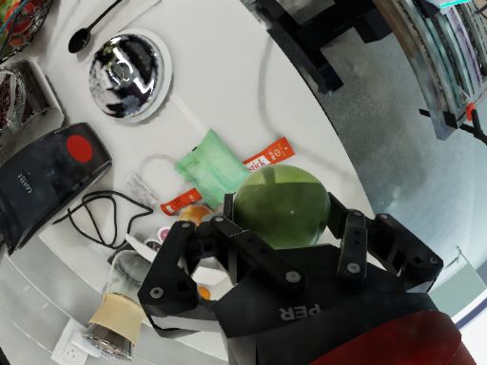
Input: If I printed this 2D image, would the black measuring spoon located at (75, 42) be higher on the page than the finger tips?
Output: yes
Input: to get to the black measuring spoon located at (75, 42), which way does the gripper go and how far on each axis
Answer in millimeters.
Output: 311 mm to the left; 221 mm up; 147 mm forward
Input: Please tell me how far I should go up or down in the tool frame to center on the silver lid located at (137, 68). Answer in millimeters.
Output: 137 mm up
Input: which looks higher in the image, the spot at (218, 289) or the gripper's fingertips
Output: the gripper's fingertips
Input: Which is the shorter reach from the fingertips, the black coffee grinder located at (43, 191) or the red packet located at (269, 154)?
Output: the red packet
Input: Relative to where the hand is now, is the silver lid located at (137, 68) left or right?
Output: left
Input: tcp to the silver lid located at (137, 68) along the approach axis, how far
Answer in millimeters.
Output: 125 mm
